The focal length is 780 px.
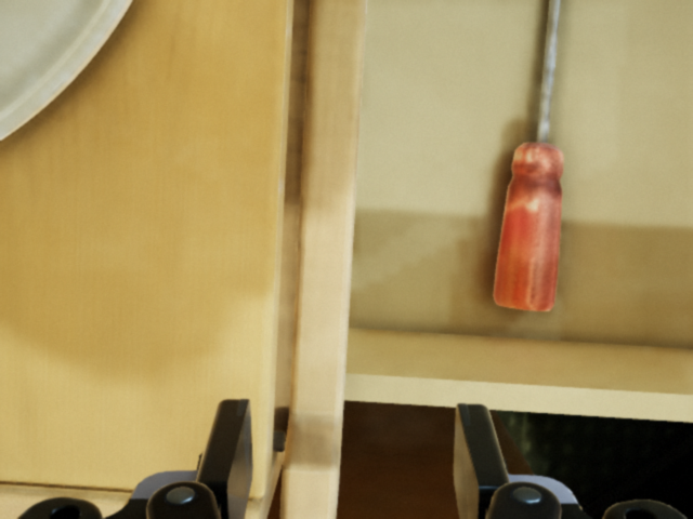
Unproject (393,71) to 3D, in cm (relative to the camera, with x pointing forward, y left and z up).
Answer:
(42.4, -2.6, 10.2)

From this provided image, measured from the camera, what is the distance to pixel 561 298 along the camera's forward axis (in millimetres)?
435

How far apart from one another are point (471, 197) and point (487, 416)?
0.269 m

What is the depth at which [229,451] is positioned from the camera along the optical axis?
15.7 cm

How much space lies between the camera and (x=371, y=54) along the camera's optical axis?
42.3 centimetres

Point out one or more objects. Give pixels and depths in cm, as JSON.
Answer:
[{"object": "red screwdriver", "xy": [536, 291], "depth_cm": 40.1}]

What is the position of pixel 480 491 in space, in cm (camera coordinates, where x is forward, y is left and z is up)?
(14.6, -2.5, -4.4)

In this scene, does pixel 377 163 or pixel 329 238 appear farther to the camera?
pixel 377 163

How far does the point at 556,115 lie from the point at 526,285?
9.8cm

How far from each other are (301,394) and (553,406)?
11.9 centimetres

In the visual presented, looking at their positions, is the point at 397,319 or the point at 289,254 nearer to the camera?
the point at 289,254

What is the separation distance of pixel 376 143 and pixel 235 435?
0.940ft

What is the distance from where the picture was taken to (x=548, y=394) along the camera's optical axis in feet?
1.102

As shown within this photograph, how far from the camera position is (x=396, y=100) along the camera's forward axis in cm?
42.5

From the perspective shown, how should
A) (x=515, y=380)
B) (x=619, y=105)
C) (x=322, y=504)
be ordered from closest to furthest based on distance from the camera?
1. (x=322, y=504)
2. (x=515, y=380)
3. (x=619, y=105)

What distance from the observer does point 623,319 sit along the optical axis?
43.5 centimetres

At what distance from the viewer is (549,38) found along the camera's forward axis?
408 mm

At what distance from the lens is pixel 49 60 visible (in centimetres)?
23.4
